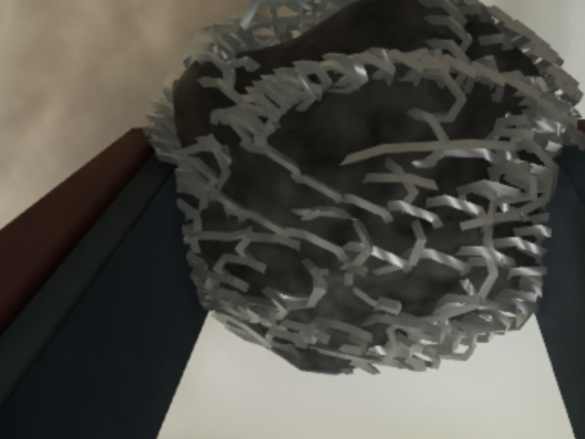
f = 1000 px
**For this image, determine the depth of the surface at [176, 286].**
about 92 mm

**For this image, determine the depth of the surface at [220, 39].**
about 91 mm

**For this image, determine the depth of the surface at [145, 187].**
about 86 mm

**For this image, determine the depth of the surface at [379, 101].**
about 87 mm

**For this image, determine the depth of the surface at [232, 49].**
about 91 mm

**For this image, determine the depth of the surface at [385, 136].**
about 88 mm

